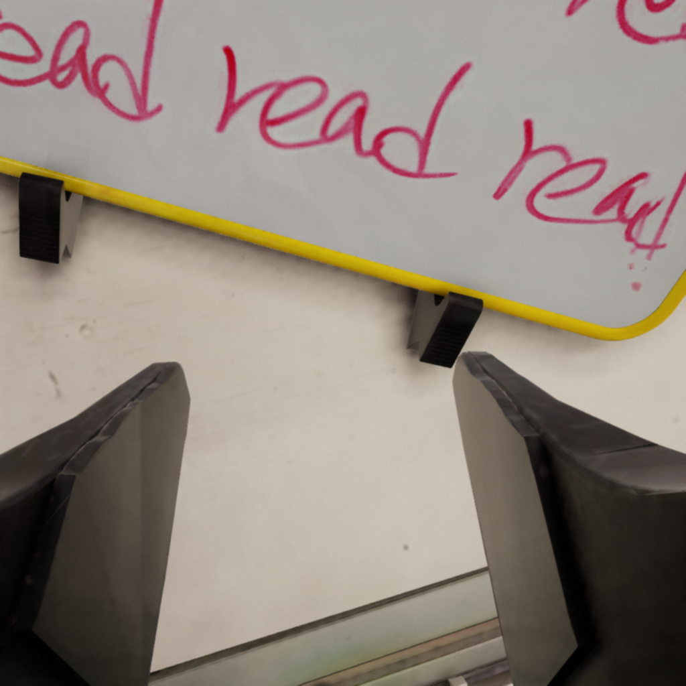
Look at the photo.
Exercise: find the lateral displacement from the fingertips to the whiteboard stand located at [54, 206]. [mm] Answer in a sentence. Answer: I'd say 83mm to the left.
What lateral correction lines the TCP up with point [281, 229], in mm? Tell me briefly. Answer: 11mm to the left, approximately.
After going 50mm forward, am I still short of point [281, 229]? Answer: Yes.
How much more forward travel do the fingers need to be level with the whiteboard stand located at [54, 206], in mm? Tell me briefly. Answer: 95mm ahead.
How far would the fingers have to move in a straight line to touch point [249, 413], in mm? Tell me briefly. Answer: 145mm away.
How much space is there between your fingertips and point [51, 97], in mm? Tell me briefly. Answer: Something like 145mm.
